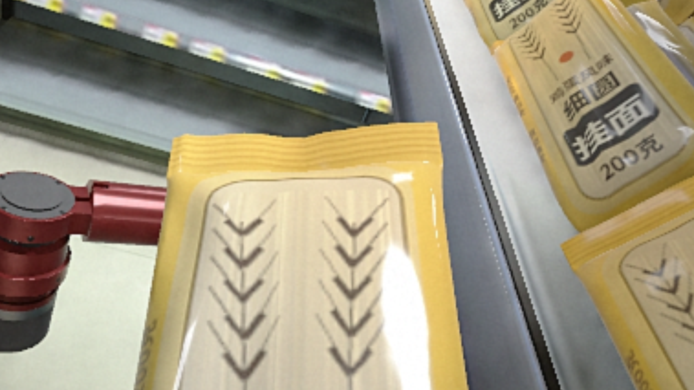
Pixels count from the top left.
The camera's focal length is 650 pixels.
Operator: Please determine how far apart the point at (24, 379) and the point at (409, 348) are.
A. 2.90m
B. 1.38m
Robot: B
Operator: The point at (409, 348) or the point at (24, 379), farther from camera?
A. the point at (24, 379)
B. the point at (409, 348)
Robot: A
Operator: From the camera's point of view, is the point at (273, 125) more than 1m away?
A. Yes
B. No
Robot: A
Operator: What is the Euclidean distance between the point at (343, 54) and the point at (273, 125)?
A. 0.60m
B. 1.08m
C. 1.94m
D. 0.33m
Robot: D
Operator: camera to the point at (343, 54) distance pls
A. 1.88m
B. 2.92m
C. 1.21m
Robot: A
